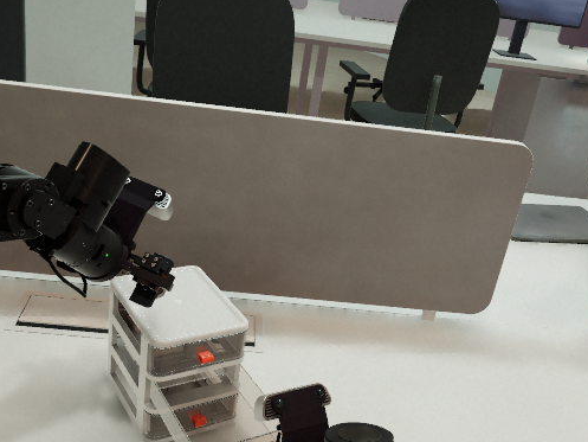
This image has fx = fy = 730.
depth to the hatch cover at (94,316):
114.9 centimetres
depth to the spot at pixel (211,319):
91.3 centimetres
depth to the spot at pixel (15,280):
121.8 centimetres
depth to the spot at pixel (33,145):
111.5 centimetres
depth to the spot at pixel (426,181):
117.9 centimetres
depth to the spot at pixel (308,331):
120.5 centimetres
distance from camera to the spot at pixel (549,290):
147.2 centimetres
